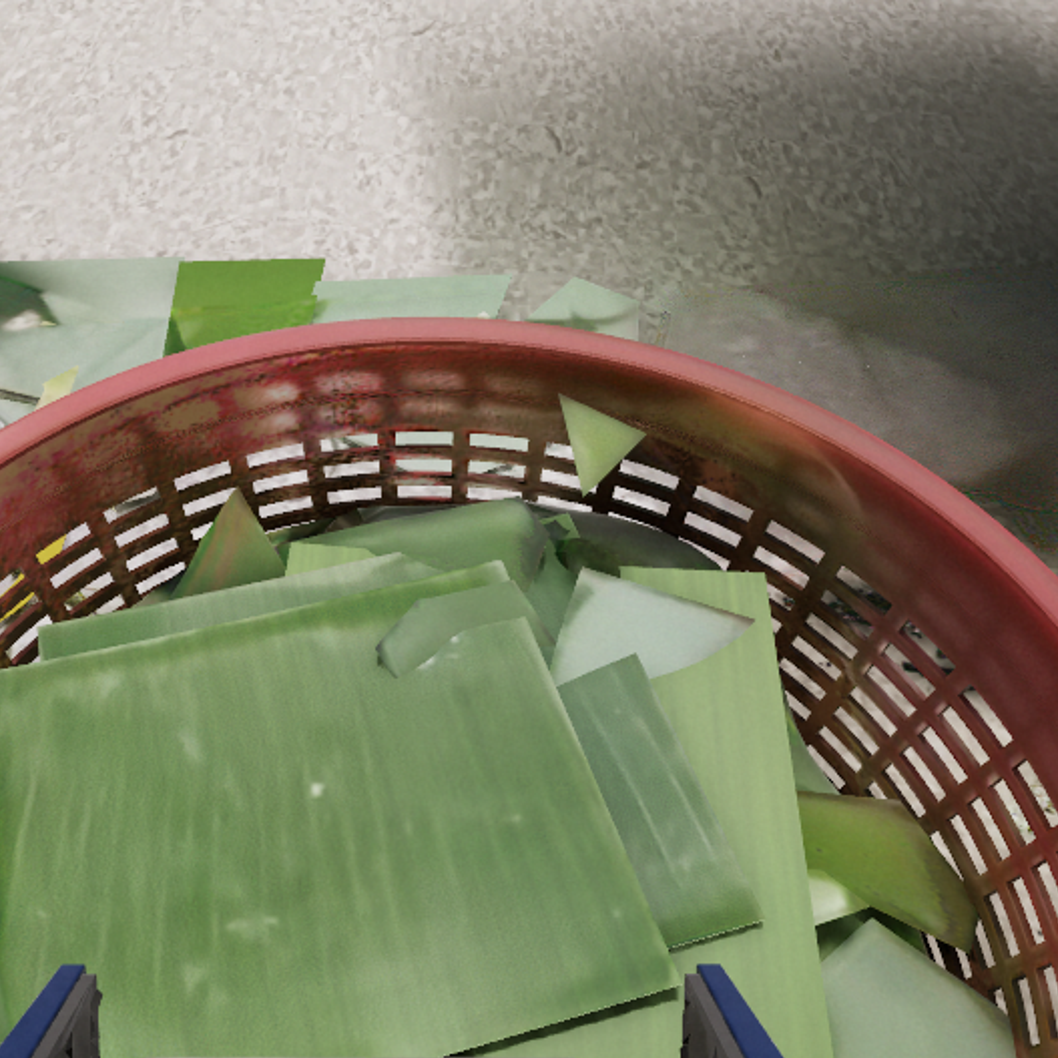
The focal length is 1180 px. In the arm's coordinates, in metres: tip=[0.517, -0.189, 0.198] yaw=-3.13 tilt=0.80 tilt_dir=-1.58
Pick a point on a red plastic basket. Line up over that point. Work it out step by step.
Red plastic basket: at (876, 512)
Spot straight below the gripper: below the picture
Error right in the picture ≈ 0.179 m
Error up in the picture ≈ 0.239 m
Picture right, in the arm's axes = (cos(yaw), sin(yaw)) = (cos(-3.13), sin(-3.13)) = (-1.000, -0.012)
Picture up, in the arm's axes = (-sin(yaw), cos(yaw)) = (0.012, -1.000)
Move = error right × picture right + error up × picture up = 0.179 × (-1.000, -0.012) + 0.239 × (0.012, -1.000) = (-0.176, -0.241) m
Goal = tip + move = (0.517, -0.189) + (-0.176, -0.241) = (0.341, -0.430) m
Distance to move = √((-0.176)² + (-0.241)²) = 0.298 m
Lined up already (within 0.02 m)? 0.298 ≥ 0.02, so no
